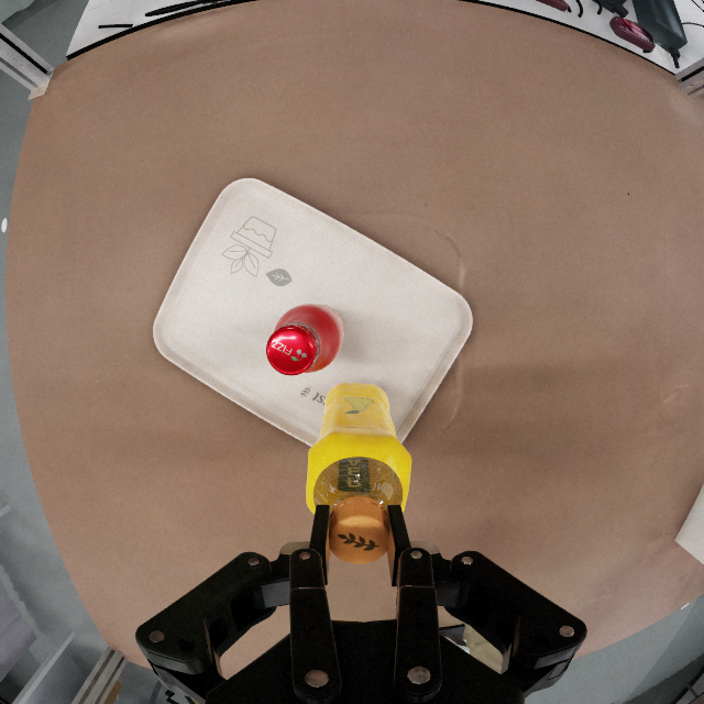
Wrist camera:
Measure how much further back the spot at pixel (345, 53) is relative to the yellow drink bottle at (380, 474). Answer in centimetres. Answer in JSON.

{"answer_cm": 14.7}

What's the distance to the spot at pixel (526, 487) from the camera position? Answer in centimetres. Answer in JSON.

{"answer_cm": 40.0}

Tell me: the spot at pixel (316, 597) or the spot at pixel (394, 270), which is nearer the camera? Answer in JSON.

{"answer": "spot at pixel (316, 597)"}

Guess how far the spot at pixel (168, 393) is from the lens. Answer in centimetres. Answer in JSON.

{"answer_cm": 38.3}

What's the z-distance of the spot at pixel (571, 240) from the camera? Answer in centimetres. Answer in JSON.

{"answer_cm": 35.9}

